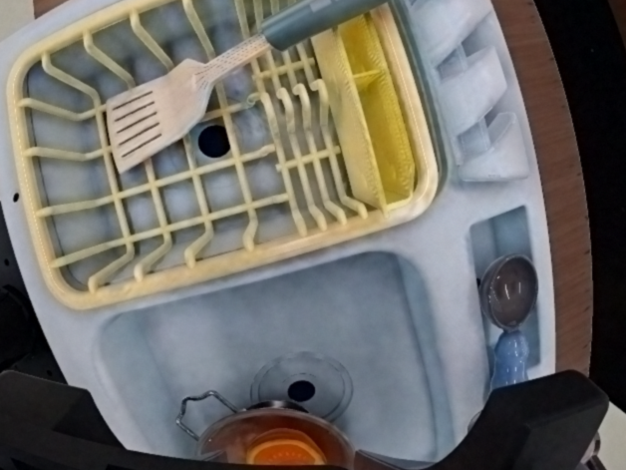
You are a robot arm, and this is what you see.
Move the jaws to point at the yellow dish rack at (391, 168): how far each way?
A: left 4.5 cm and up 11.8 cm
B: right 4.5 cm and up 11.8 cm
C: right 4.5 cm and down 11.8 cm
D: left 4.5 cm and down 11.8 cm
B
Would the hand remain short of the blue handled spoon following a 6 cm forward move along its axis?
A: Yes
B: No
B
Compute the distance along the gripper's forward axis from the finger tips to the yellow dish rack at (391, 168).
A: 4.9 cm
B: 2.8 cm
C: 1.6 cm
A
Which of the point at (205, 62) and the point at (206, 240) has the smaller distance to the fingertips?
A: the point at (206, 240)
B: the point at (205, 62)
A
What movement along the gripper's own three axes takes its tips to the point at (299, 73)?
A: right 0.6 cm, up 16.8 cm and forward 9.7 cm
B: right 0.6 cm, down 16.8 cm and forward 9.7 cm
A
